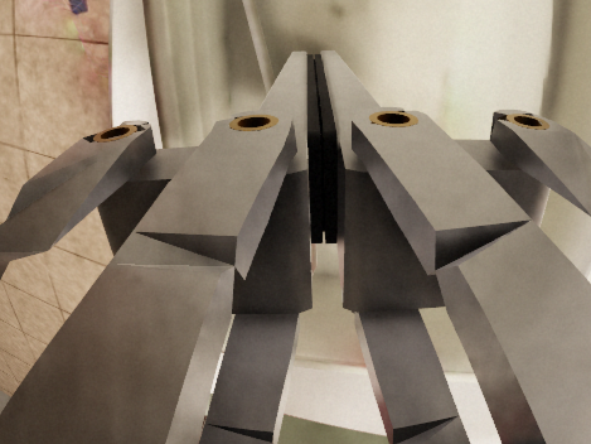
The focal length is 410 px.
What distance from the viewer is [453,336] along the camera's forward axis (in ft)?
0.473

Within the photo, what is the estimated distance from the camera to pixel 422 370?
48 mm

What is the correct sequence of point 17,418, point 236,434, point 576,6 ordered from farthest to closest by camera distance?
point 576,6 → point 236,434 → point 17,418

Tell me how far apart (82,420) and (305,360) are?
134mm

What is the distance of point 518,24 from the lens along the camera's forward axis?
0.105 meters

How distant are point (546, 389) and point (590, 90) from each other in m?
0.119

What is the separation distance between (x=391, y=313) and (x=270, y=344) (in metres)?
0.018

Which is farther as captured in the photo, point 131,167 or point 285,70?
point 285,70

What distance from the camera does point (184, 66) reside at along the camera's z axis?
0.102 m

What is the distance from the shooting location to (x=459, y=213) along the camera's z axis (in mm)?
29

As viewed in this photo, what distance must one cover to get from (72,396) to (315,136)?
0.162ft

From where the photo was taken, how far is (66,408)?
0.052ft

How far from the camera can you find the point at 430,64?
0.119 m

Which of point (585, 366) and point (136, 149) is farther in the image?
point (136, 149)

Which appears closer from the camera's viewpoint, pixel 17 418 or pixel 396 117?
pixel 17 418

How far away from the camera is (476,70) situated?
116 millimetres

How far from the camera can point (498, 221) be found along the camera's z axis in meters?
0.027

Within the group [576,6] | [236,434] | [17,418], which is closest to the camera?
[17,418]

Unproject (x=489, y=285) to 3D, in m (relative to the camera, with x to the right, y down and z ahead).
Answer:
(0.011, 0.004, 0.022)

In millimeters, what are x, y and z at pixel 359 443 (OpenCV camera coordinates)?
(65, 227, 376)

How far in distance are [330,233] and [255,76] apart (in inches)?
3.39

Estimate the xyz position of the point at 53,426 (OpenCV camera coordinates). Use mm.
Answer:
(-11, 9, 15)
